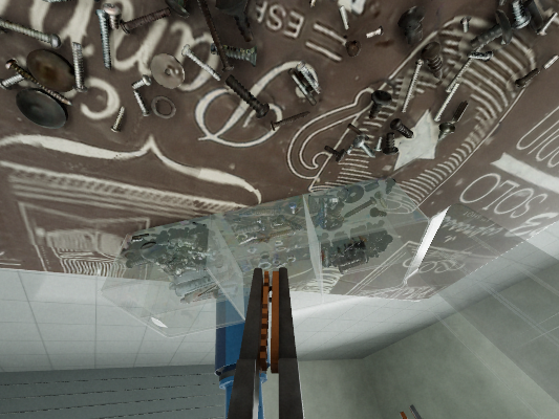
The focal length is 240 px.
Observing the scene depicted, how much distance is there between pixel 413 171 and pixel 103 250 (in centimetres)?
21.5

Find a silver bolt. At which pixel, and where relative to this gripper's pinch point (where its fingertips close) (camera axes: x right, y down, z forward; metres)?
(80, 82), offset (-0.072, -0.083, -0.026)

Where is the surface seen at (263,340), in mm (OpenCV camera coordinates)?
(-6, 49, 90)

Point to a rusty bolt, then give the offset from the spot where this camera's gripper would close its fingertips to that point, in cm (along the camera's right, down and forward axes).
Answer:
(134,22), offset (-4.6, -9.8, -3.6)

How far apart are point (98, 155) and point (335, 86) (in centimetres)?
11.8

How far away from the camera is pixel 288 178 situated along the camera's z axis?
14.5 centimetres

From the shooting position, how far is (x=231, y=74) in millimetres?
99

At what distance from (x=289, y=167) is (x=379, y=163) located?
5.6 cm

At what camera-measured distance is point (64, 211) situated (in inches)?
5.42

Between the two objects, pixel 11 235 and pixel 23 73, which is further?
pixel 11 235

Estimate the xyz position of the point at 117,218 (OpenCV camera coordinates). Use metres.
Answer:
(-0.099, 0.005, 0.147)

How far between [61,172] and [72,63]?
5.7cm

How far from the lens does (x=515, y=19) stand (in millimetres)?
100

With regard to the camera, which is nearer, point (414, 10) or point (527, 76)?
point (414, 10)

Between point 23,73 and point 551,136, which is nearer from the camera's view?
point 23,73

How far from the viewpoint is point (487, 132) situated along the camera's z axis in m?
0.143

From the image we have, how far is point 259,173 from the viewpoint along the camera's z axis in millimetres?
139

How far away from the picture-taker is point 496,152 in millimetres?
155

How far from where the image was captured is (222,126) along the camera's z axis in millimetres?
116
